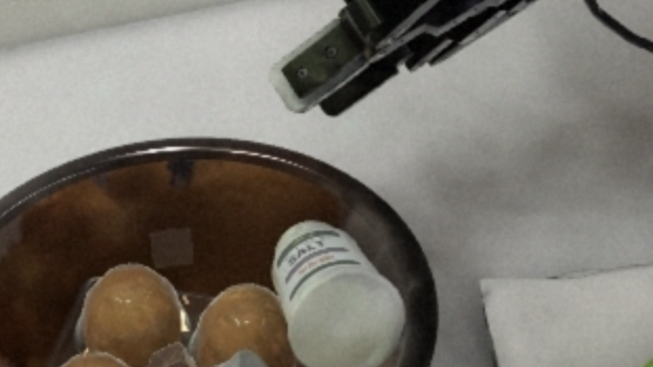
Prompt: distance from camera to point (578, 258)?
Response: ~0.577 meters

Prompt: So which is further, point (351, 137) or the toy salt shaker @ (351, 303)?
Response: point (351, 137)

Prompt: Which has the larger distance to the camera, point (351, 321) or point (572, 309)?
Response: point (572, 309)

Prompt: Tell me how far into the scene point (297, 55) sits, measured from the camera.
Response: ~0.477 meters

Prompt: How far is point (408, 168) from where the picture was taken?
Response: ~0.627 meters

